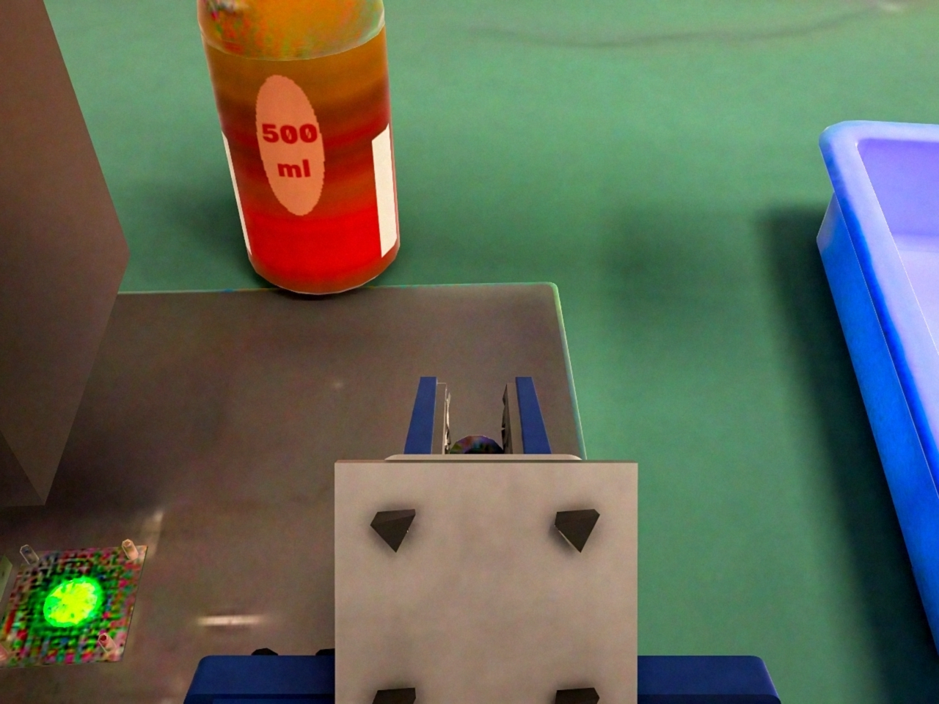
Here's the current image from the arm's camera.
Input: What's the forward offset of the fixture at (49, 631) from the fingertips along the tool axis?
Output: 0.048 m
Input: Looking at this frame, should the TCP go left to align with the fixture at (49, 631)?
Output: yes
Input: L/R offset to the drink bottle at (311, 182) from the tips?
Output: 0.066 m to the left
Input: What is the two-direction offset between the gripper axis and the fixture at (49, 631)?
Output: 0.139 m to the left / 0.103 m down
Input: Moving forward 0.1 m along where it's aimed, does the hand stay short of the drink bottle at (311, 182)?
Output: yes
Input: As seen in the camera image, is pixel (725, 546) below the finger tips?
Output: yes
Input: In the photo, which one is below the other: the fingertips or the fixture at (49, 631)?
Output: the fixture at (49, 631)
